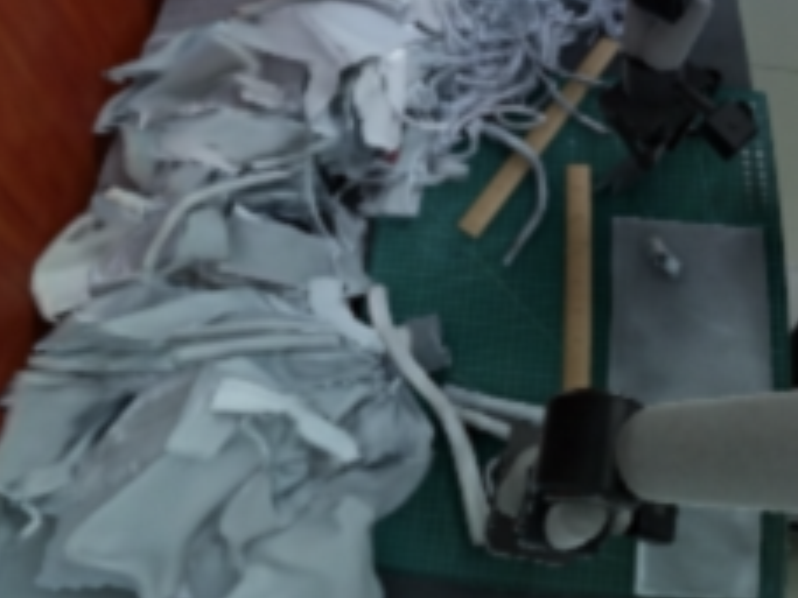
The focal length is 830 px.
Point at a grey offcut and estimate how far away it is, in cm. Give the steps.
Location: (253, 253)
Edge pixels: (228, 242), (335, 266)
Size in the image = sqrt((335 - 228)**2 + (266 - 242)**2) = 110 px
True size ~ 11.8 cm
Distance from the camera = focal length * true size / size in the image = 830 * 11.8 / 110 = 89.0 cm
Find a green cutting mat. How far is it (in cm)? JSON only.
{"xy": [523, 340], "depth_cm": 81.8}
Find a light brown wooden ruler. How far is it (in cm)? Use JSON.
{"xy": [579, 302], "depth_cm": 81.8}
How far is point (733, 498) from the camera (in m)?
0.369
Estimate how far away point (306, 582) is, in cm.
72.5
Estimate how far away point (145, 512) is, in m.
0.765
